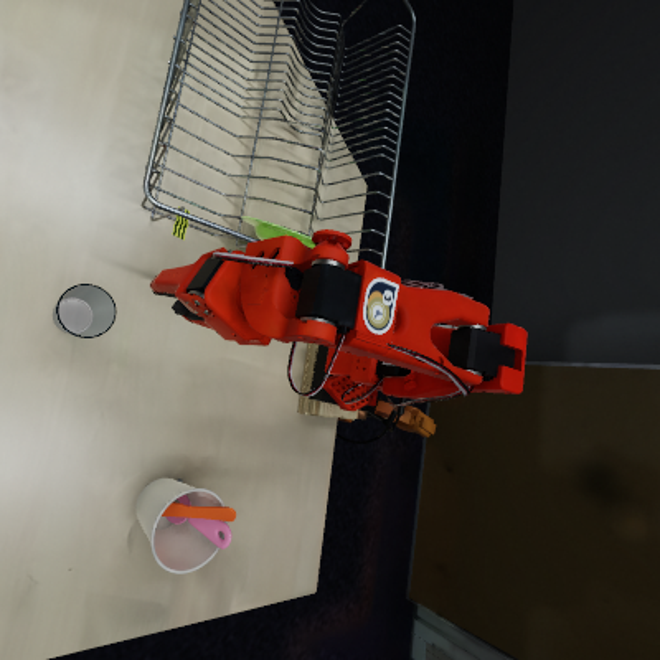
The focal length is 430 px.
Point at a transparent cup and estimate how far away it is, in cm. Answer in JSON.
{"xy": [81, 319], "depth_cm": 41.2}
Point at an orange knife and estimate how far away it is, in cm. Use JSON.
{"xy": [225, 512], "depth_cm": 39.8}
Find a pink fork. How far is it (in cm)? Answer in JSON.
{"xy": [208, 530], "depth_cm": 40.6}
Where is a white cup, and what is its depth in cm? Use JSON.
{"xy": [185, 540], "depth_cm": 42.5}
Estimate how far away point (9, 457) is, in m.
0.376
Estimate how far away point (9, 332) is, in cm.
37.8
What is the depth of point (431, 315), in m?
0.281
